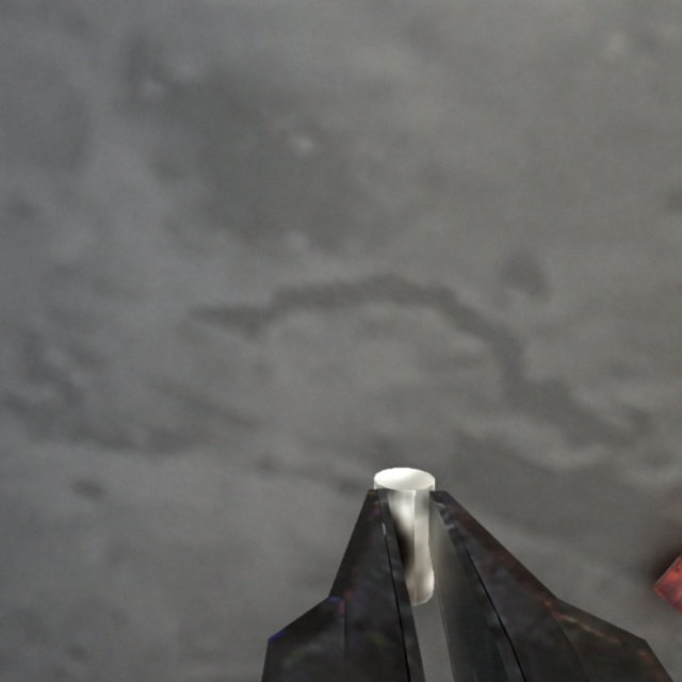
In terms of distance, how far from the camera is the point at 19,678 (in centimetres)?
15.1

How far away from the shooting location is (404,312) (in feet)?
0.453

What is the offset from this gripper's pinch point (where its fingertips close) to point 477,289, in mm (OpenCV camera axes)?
(27, -38, 58)

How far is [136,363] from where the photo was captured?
14.0 centimetres

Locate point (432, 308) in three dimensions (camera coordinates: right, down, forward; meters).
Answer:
(0.024, -0.009, 0.138)

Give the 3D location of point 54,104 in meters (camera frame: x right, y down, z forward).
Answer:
(-0.074, -0.061, 0.133)

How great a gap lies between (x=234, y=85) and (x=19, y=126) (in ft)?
0.187

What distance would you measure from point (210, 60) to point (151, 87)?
1.7 cm

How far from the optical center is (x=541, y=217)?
13.5cm

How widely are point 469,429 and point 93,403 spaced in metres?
0.104

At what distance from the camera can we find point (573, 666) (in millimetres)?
40

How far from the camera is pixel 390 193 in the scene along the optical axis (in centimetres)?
13.5

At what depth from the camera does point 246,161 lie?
0.134 metres

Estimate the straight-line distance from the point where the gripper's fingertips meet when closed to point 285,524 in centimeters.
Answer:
7.6

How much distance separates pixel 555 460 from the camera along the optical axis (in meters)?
0.143

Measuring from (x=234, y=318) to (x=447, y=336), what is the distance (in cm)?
5.7

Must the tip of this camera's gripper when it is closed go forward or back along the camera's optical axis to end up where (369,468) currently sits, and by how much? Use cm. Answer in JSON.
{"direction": "forward", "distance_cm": 6.4}

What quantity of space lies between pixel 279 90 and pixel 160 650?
160mm

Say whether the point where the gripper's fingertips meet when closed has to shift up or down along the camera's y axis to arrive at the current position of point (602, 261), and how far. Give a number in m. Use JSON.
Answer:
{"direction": "up", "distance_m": 0.045}

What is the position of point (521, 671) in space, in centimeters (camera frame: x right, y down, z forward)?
(1.4, 2.6, 4.0)

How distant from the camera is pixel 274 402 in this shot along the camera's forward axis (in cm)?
14.1

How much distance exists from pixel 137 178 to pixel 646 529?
6.65 inches
